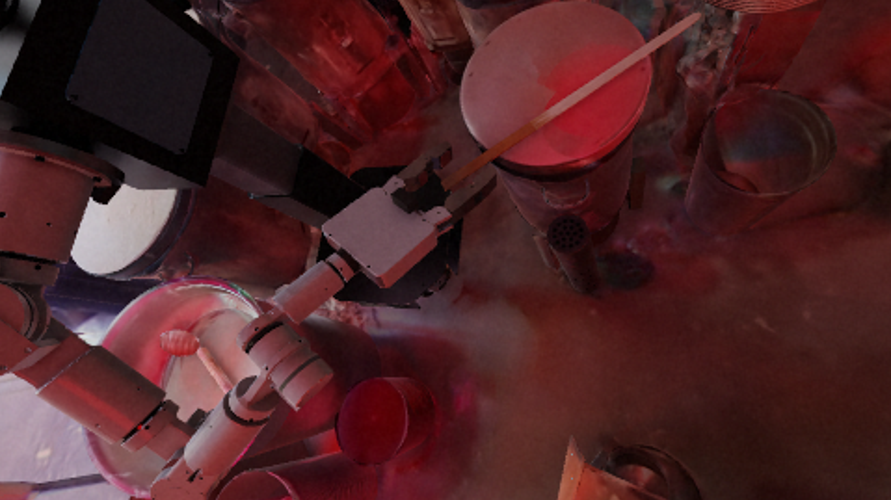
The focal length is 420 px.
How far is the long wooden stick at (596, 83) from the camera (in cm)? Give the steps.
True size ≈ 59.3 cm
Edges: (442, 186), (701, 14)
Size in pixels = √((701 - 442)² + (186 - 14)²) = 311 px
Depth = focal length · true size / size in pixels = 420 · 59.3 / 311 = 80.1 cm
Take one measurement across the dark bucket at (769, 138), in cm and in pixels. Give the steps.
True size ≈ 30.0 cm
Edges: (718, 108), (783, 202)
Size in pixels = √((783 - 718)² + (202 - 108)²) = 114 px
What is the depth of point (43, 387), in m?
0.600
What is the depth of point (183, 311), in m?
1.193
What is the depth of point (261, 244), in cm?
132.2
